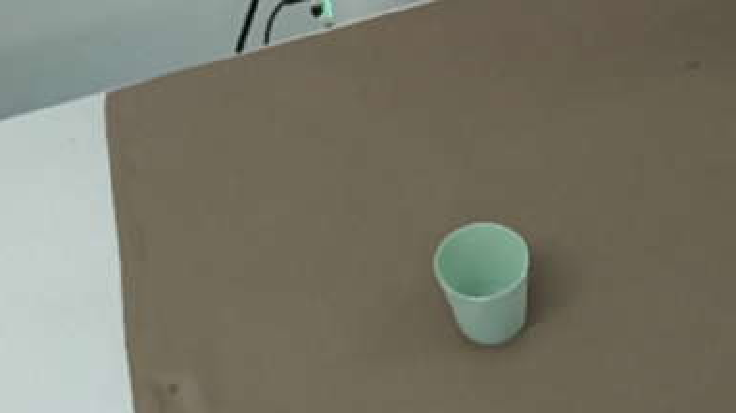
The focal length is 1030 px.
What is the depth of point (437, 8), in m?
1.166
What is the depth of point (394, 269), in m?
0.945
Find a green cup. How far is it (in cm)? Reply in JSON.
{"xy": [477, 258], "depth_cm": 88.2}
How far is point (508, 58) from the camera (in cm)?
109.5
